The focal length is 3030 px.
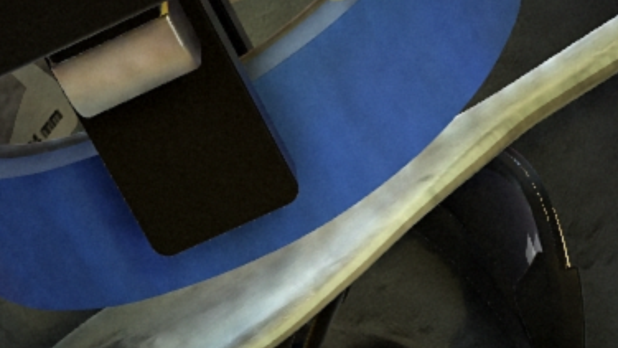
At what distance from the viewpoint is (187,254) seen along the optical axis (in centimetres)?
41.7

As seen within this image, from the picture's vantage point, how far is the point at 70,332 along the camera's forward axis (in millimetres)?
590

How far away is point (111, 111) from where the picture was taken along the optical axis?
39.8 cm

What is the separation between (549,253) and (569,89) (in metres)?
0.030

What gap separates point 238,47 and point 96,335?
163mm

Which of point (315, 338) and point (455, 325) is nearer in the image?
point (315, 338)

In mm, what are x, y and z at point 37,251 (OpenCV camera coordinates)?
(-38, 11, 426)

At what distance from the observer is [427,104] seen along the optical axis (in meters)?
0.419

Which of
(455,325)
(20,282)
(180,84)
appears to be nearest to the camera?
(180,84)

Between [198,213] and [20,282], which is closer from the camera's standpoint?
[198,213]

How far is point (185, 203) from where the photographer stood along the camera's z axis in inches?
15.94

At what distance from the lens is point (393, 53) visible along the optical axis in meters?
0.415

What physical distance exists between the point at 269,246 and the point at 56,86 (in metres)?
0.076

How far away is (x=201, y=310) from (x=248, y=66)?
15.2 cm

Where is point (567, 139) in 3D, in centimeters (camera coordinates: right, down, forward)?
(5.1, -0.7, 59.8)

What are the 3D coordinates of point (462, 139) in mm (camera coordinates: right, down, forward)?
(28, -6, 551)

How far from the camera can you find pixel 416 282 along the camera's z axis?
60.4 cm

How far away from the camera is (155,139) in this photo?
1.313 feet

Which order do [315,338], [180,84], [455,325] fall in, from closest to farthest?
[180,84], [315,338], [455,325]

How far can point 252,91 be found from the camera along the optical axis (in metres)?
0.402

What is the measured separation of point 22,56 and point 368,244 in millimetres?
180

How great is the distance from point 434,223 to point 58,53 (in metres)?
0.228
